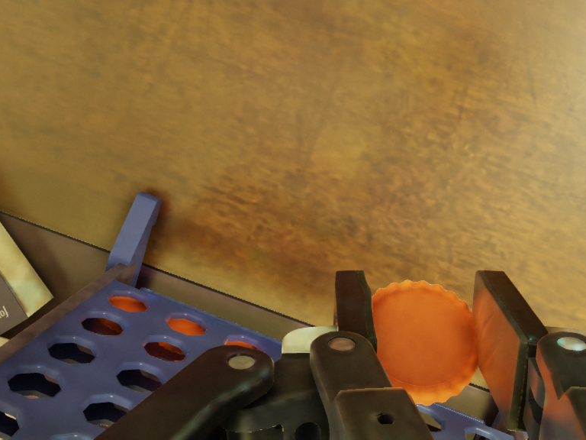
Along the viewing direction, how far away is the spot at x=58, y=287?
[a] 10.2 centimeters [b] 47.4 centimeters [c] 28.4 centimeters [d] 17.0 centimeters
[b]
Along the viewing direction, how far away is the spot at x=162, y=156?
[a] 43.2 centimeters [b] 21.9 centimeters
[a]
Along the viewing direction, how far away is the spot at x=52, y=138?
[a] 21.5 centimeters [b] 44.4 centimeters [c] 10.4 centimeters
[b]
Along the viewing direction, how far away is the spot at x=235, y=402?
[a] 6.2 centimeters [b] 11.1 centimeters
[b]
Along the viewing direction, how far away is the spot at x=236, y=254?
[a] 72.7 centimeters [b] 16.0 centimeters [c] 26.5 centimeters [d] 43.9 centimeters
[d]
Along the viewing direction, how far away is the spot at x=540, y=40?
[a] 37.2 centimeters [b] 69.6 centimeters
[a]
